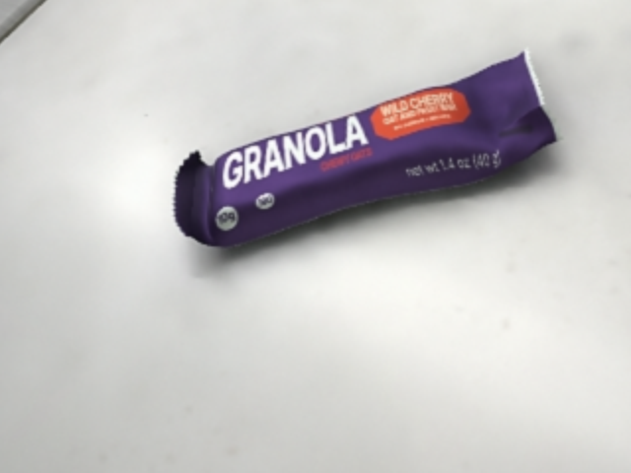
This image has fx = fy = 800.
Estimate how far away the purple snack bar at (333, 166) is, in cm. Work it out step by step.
Real size ~ 13.9 cm
Edge pixels: (173, 216), (542, 102)
Size in the image = sqrt((542 - 173)**2 + (216 - 102)**2) = 386 px
Depth = focal length * real size / size in the image = 800 * 13.9 / 386 = 28.8 cm
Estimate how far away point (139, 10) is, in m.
0.41
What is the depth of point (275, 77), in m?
0.35
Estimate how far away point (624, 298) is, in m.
0.25
